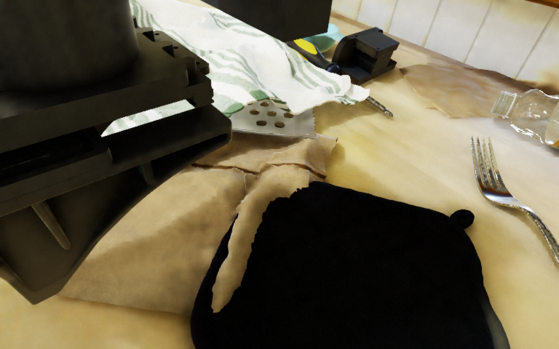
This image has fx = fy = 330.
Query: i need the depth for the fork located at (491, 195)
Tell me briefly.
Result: About 28.3 cm.
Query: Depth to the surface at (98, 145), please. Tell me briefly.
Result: Roughly 11.4 cm.
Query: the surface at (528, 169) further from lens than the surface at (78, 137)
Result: yep
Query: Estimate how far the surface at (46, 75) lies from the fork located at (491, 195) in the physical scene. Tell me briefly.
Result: 31.5 cm
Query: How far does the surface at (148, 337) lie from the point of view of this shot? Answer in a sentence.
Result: That's 17.6 cm.
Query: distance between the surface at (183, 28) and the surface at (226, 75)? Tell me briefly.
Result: Straight line: 25.3 cm.
